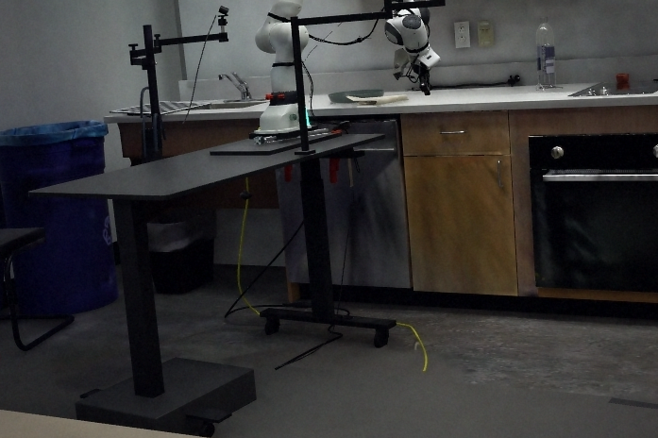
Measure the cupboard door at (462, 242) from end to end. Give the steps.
Real size ≈ 56.3 cm
Edge pixels: (457, 155), (465, 293)
Size in pixels = √((465 - 457)² + (293 - 155)²) = 138 px
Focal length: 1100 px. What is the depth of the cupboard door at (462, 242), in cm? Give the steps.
Distance from the camera = focal length × real size / size in pixels = 1100 × 56.3 / 138 = 448.8 cm
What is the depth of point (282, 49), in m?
3.970
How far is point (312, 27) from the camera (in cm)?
522.8
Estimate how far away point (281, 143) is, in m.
3.975
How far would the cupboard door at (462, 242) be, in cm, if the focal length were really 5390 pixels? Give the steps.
Distance from the camera = focal length × real size / size in pixels = 5390 × 56.3 / 138 = 2199.0 cm
